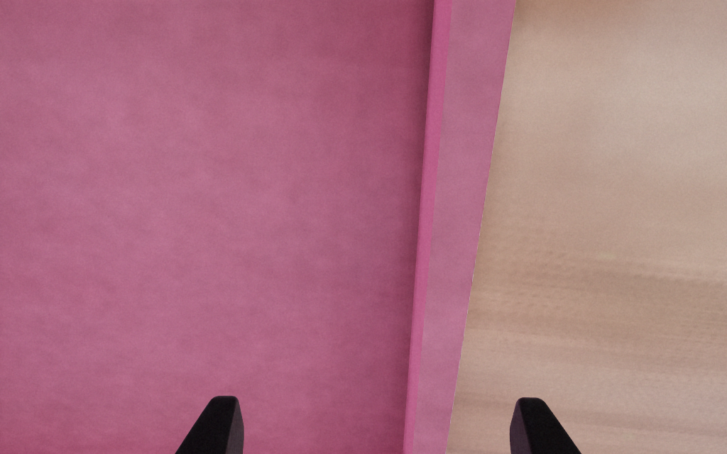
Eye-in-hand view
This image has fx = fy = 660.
- How far do the fingertips need to slide left or right to match up with the surface at (236, 377)?
A) left 41 mm
B) right 41 mm
- A
- Estimate the left/right move needed to align the gripper with the surface at (332, 15).
- Left 8 mm.
- What's the distance between the gripper's fingertips and the surface at (419, 62)?
A) 190 mm
B) 66 mm
C) 112 mm
D) 39 mm
- B
- Approach-axis distance from fingertips to the surface at (332, 15), please.
A) 56 mm
B) 19 mm
C) 97 mm
D) 32 mm
- A
